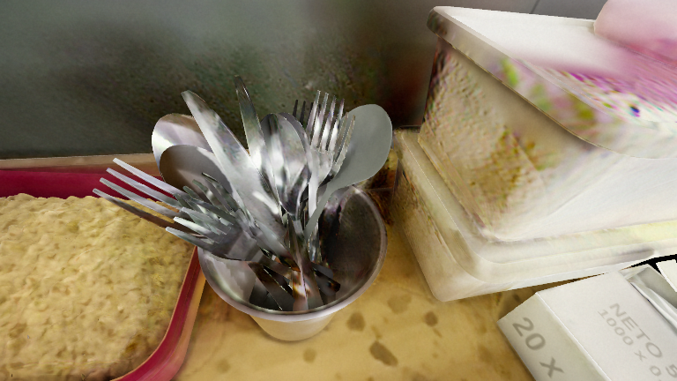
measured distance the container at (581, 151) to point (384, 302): 8.5 inches.
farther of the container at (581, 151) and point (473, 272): Point (473, 272).
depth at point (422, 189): 10.2 inches.
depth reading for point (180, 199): 6.1 inches.
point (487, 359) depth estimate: 10.4 inches.
